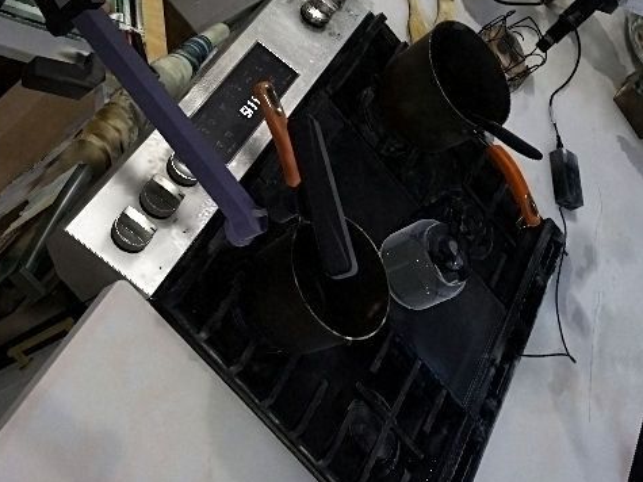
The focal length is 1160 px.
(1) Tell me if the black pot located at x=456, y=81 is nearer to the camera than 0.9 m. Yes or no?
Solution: no
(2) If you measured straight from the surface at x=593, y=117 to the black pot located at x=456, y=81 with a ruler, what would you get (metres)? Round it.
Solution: ~0.6 m
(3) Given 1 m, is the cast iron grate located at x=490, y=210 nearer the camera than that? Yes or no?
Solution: no
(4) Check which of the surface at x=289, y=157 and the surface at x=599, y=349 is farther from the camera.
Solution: the surface at x=599, y=349
